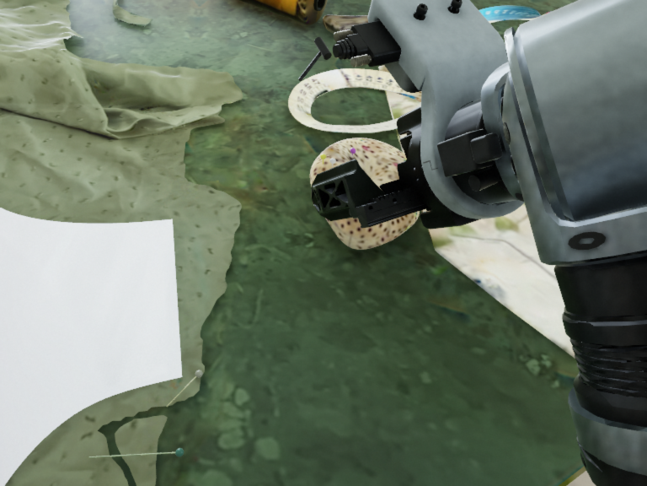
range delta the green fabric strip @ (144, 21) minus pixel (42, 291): 0.214m
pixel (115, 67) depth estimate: 0.441m
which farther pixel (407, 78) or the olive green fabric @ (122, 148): the olive green fabric @ (122, 148)
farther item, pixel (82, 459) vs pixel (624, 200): pixel (82, 459)
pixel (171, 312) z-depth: 0.300m
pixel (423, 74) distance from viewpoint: 0.238m
